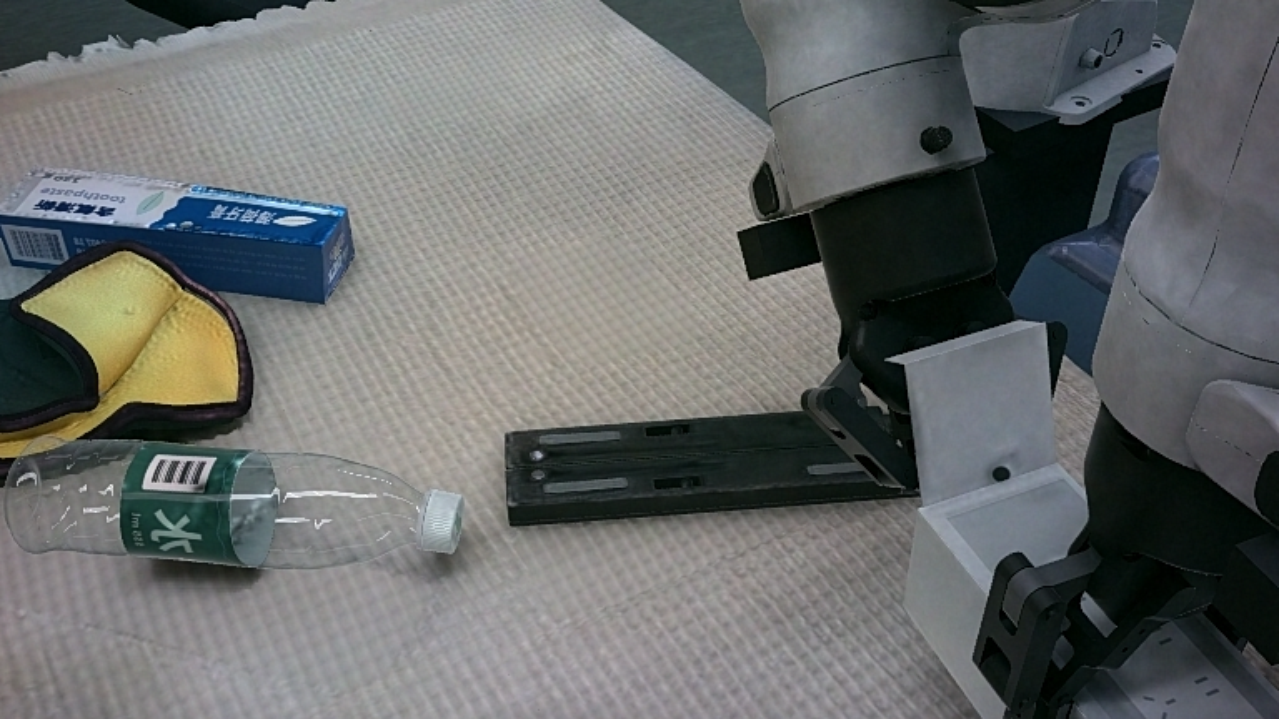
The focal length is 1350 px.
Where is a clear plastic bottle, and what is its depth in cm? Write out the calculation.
Position in the image: (145, 511)
Endpoints: (214, 564), (221, 447)
Size in the image = sqrt((221 - 214)^2 + (564 - 447)^2) = 117 px
True size ≈ 5.9 cm
Distance = focal length * true size / size in the image = 1350 * 5.9 / 117 = 68.1 cm
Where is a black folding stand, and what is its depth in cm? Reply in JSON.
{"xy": [668, 468], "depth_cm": 73.9}
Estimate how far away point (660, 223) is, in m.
0.95
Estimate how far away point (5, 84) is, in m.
1.12
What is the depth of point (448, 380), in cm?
82.4
